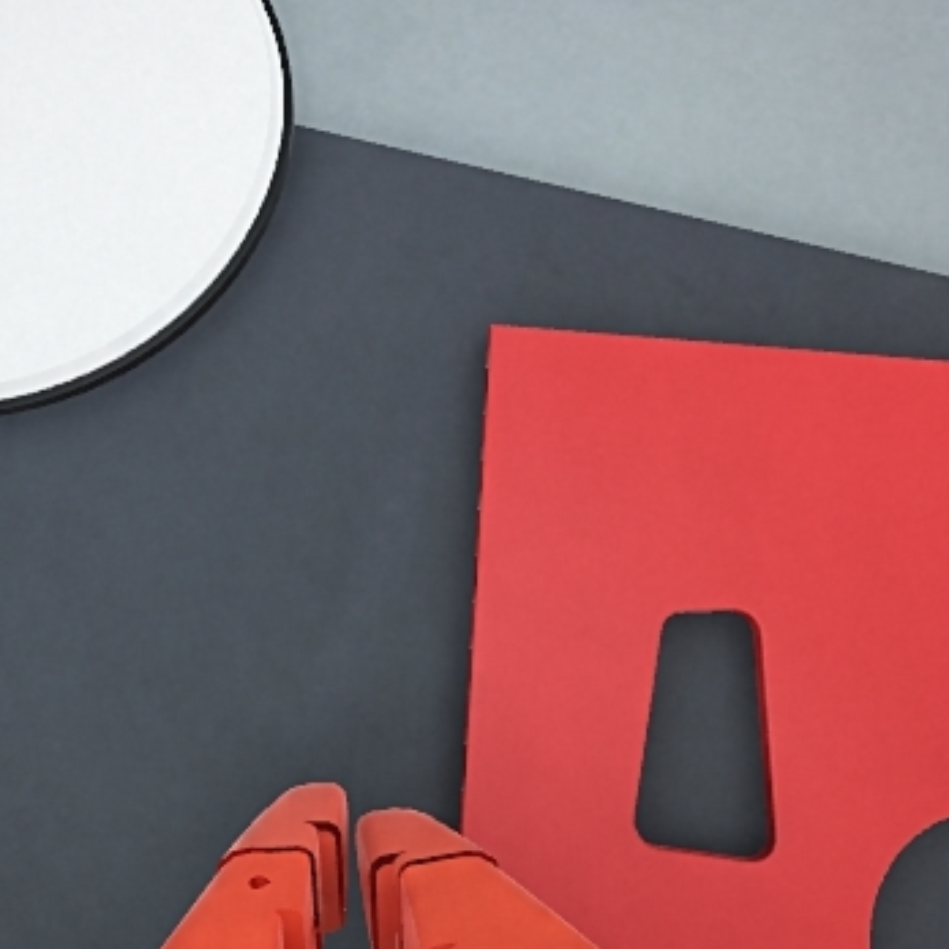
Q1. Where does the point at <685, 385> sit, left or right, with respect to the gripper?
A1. right

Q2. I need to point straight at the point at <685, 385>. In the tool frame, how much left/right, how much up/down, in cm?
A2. right by 3.8 cm and up by 2.7 cm

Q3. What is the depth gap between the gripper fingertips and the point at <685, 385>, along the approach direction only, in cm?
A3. about 6.2 cm

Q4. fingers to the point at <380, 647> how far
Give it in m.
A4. about 0.045 m

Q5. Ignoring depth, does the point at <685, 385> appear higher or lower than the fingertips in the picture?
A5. higher

